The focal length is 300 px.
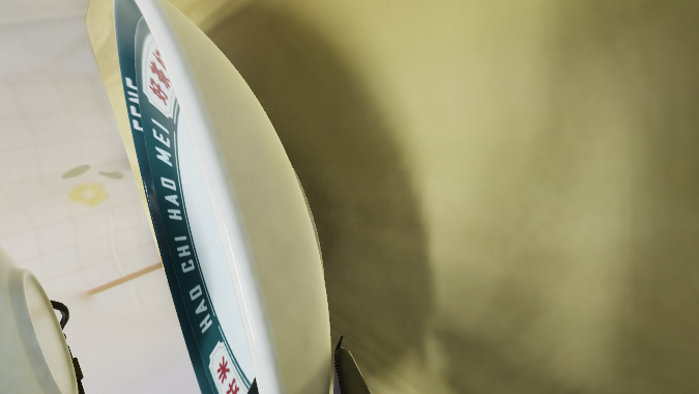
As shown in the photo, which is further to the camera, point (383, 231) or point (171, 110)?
point (171, 110)

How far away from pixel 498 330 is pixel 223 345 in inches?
6.16

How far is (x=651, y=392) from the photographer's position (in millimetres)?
60

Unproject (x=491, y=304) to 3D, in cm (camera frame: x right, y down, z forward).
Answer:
(3.6, 2.8, 8.0)

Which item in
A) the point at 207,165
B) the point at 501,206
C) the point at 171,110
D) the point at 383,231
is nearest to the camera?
the point at 207,165

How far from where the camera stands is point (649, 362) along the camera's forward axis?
59 millimetres

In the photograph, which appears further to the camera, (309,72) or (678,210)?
(309,72)

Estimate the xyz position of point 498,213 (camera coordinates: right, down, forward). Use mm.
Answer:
(34, 4, 71)

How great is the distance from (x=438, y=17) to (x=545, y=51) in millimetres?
24

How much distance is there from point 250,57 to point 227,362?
6.35 inches

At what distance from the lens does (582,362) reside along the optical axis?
6.8 cm

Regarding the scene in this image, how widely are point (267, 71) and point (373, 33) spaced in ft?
0.190

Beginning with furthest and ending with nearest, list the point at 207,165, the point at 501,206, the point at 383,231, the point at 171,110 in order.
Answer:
the point at 171,110
the point at 383,231
the point at 501,206
the point at 207,165

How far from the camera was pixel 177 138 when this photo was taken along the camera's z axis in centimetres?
16.1

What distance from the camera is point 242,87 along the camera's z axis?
0.243ft

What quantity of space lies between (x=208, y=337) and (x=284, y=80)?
163 mm

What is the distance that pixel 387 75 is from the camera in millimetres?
82

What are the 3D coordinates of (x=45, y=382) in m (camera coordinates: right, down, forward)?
(-0.165, 0.100, 0.155)

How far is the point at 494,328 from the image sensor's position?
0.081 meters

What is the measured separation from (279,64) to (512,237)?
99 millimetres

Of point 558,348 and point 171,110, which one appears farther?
point 171,110

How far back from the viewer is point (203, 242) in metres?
0.186

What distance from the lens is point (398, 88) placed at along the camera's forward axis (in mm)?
81
